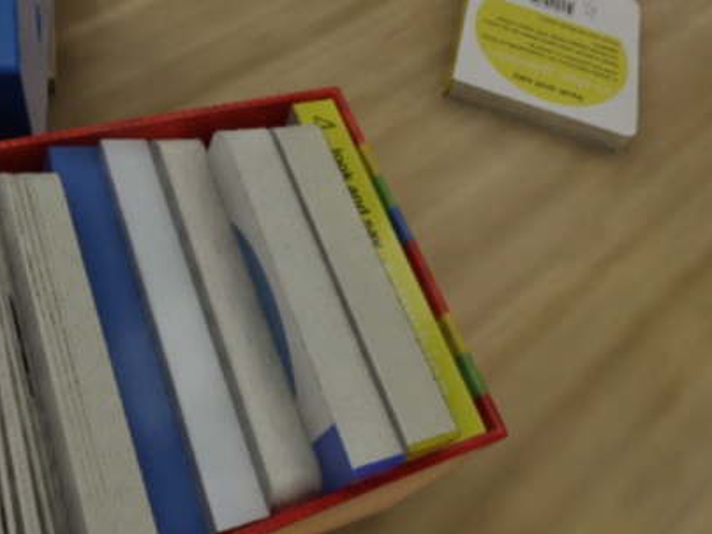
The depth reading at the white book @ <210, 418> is 6.1 inches.
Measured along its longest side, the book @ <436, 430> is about 3.4 inches.
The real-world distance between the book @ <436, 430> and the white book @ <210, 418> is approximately 1.9 inches.
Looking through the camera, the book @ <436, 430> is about 5.9 inches away.
